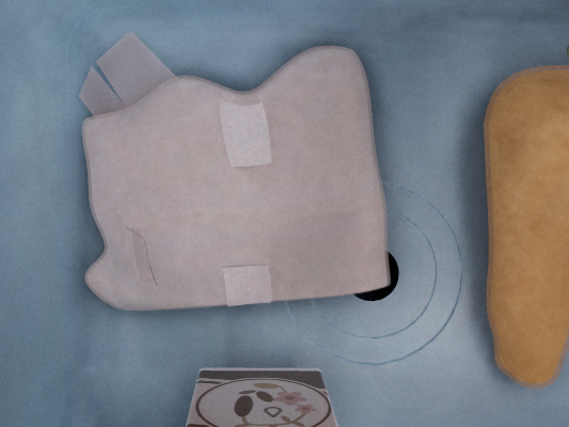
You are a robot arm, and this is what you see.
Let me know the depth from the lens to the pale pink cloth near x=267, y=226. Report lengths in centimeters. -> 22.4
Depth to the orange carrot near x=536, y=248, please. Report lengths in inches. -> 8.5
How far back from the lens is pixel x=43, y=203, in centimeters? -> 21.9
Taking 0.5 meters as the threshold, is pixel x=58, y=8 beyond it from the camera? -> no
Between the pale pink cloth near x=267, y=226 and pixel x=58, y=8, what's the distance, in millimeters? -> 89
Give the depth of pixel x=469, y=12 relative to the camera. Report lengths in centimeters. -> 22.9
